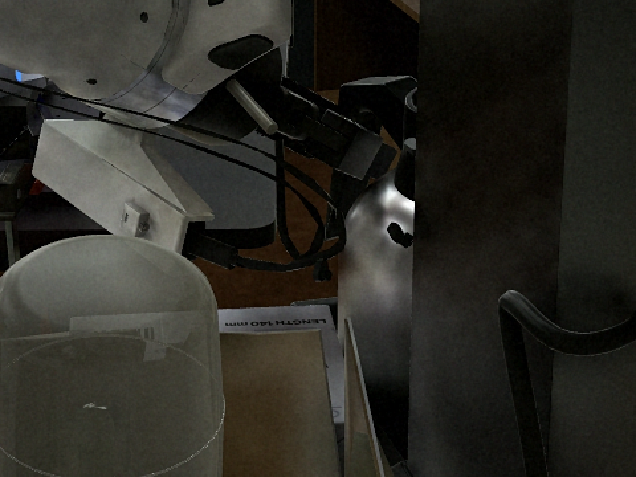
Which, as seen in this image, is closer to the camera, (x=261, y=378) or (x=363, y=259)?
(x=261, y=378)

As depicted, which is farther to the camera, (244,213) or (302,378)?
(244,213)

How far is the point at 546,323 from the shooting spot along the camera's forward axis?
733 mm

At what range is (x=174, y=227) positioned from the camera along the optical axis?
99.4 centimetres

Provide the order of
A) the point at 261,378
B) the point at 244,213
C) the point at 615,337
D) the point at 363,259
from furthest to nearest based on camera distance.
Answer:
the point at 244,213, the point at 363,259, the point at 261,378, the point at 615,337

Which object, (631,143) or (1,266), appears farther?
(1,266)

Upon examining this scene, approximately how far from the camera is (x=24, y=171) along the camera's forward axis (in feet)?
4.910

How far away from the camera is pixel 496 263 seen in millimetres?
807

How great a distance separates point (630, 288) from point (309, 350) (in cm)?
22.5

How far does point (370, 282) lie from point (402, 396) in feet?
0.214

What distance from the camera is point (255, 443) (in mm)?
954

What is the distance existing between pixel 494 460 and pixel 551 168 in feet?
0.510

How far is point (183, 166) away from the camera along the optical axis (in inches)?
63.41

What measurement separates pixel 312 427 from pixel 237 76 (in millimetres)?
198

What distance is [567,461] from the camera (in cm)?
77.4

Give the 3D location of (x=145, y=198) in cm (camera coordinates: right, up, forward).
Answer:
(-9.0, 2.1, 101.0)

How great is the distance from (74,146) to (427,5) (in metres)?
0.268

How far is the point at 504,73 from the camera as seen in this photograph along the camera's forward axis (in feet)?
2.549

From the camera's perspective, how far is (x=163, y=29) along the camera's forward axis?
97.0cm

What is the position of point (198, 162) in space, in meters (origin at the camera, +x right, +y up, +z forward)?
(-0.101, 0.064, 1.619)

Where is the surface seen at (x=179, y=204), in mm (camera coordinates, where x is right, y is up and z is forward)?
(-71, 17, 994)

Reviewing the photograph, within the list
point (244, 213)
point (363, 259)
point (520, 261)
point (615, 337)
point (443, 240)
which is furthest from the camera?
point (244, 213)

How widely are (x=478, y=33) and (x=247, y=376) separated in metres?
0.230
